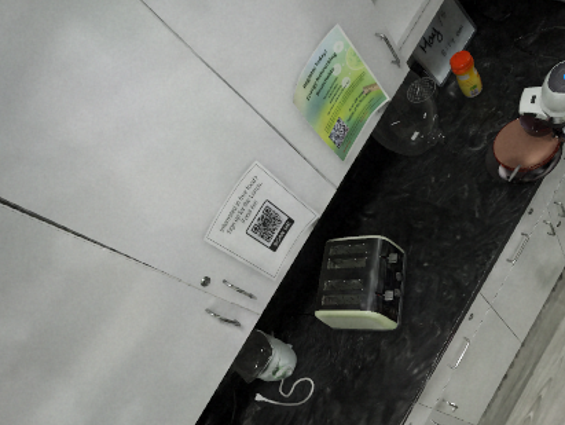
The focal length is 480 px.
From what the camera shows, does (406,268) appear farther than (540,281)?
No

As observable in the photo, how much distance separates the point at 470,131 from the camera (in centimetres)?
168.6

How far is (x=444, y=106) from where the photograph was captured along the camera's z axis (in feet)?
5.906

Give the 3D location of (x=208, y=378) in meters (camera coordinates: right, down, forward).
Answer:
(-0.187, 0.422, 1.213)

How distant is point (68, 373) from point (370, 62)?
985 millimetres

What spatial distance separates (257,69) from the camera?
1.032m

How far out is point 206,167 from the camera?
1.024m

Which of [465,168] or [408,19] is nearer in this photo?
[408,19]

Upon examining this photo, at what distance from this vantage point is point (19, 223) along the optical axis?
825 millimetres

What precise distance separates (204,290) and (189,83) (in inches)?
18.01

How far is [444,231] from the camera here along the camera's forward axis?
1.572m

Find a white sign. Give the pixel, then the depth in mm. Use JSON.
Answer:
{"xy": [270, 235], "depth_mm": 1197}

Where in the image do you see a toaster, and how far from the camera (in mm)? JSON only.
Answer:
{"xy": [347, 301], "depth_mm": 1555}

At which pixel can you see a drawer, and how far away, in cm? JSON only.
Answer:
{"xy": [485, 290], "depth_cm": 150.6}

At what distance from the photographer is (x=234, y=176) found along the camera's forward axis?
1.076 meters

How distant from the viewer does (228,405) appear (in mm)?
1757

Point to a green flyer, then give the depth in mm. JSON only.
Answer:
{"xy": [351, 94], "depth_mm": 1224}

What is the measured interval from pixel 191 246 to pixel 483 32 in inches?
57.34

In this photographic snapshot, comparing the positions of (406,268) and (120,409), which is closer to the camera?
(120,409)

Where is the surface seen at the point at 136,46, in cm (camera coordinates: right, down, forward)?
(-24.5, -27.9, 86.2)

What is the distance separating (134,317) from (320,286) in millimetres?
689
